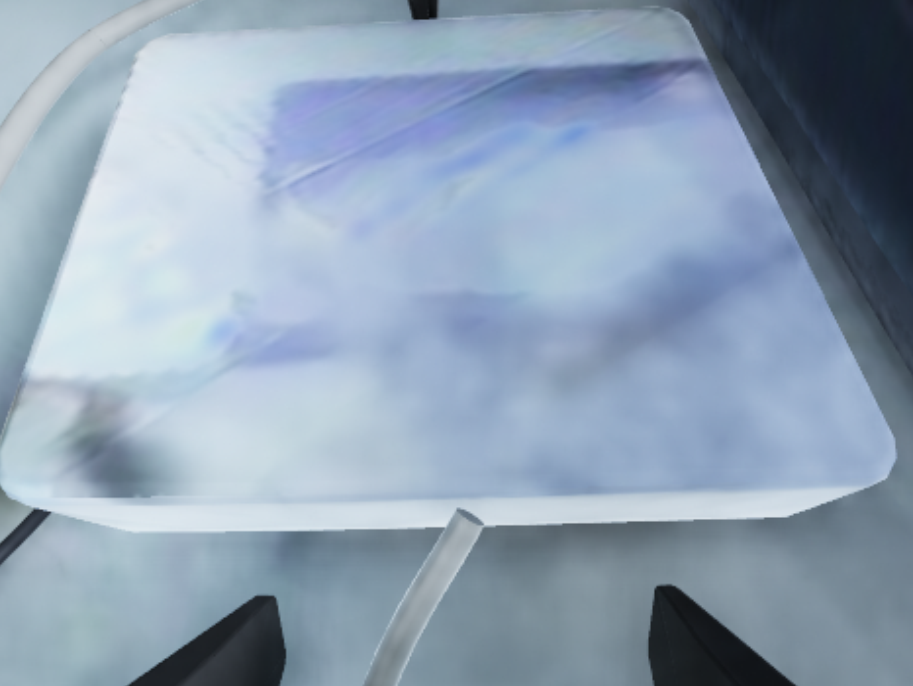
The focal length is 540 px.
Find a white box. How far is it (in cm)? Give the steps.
Position in the image: (604, 353)
Opposite edges: (55, 281), (805, 259)
Span in the image = sqrt((805 - 55)**2 + (281 - 259)**2) = 750 px
Real span ~ 13.8 cm
Depth = focal length * real span / span in the image = 540 * 13.8 / 750 = 9.9 cm
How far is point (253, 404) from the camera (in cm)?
8.8
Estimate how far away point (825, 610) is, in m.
0.110
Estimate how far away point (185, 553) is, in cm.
11.4
